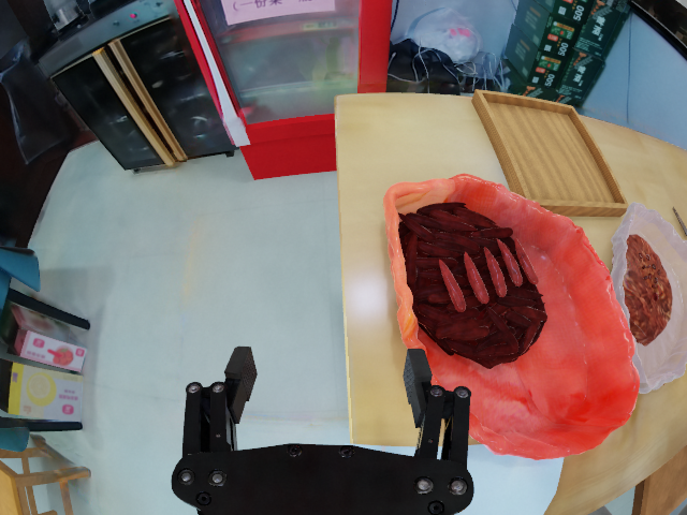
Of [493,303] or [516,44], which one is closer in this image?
[493,303]

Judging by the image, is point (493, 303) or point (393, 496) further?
point (493, 303)

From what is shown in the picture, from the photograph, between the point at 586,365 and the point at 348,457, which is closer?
the point at 348,457

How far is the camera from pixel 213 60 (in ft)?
2.27

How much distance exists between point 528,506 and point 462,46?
1.54 metres

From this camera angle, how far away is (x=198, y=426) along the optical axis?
0.09 m

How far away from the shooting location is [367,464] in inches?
2.94

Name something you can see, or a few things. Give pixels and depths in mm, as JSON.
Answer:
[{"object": "wooden tray", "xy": [587, 135], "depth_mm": 343}, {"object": "cardboard carton", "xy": [579, 71], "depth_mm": 928}]

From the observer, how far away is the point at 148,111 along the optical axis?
0.94 metres

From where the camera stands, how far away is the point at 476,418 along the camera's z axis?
0.596 feet

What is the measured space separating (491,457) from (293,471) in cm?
23.8

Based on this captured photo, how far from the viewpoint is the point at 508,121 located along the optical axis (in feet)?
1.20

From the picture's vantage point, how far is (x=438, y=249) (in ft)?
0.89

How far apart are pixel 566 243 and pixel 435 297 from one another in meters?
0.16

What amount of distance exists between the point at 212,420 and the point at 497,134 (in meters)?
0.41

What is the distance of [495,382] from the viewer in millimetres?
239

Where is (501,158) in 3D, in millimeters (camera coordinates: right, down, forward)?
(203, -127, 335)

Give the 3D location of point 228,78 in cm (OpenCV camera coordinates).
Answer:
(-36.1, -55.9, 78.0)
